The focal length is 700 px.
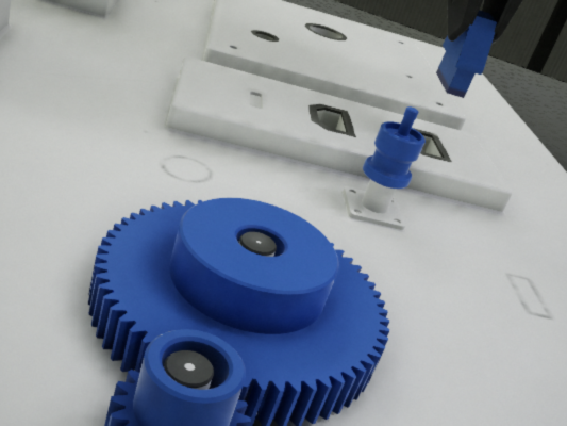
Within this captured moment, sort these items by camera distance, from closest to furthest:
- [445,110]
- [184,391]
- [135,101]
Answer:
[184,391]
[135,101]
[445,110]

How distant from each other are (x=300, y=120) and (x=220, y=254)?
0.11m

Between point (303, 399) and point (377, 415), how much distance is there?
0.064 ft

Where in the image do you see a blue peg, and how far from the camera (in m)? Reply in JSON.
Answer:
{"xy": [481, 36], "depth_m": 0.228}

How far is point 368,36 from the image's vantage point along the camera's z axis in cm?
36.7

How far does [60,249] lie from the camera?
0.502 feet

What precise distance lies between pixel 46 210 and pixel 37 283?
0.03 meters

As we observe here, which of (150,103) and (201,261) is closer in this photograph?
(201,261)

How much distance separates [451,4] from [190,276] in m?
0.15

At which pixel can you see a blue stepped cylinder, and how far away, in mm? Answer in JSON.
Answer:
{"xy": [394, 154], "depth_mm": 198}

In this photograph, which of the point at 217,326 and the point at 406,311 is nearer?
the point at 217,326

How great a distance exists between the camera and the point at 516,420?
0.15 metres

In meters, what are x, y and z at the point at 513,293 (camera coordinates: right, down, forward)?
(0.064, 0.022, 0.195)

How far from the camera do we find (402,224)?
0.21 m

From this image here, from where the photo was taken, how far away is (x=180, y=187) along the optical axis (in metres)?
0.19

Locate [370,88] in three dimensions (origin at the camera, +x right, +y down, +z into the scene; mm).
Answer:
(36, -51, 290)

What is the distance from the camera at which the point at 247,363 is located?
0.12 meters

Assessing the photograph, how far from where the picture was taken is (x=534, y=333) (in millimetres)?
180

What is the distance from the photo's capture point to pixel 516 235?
22.9 cm
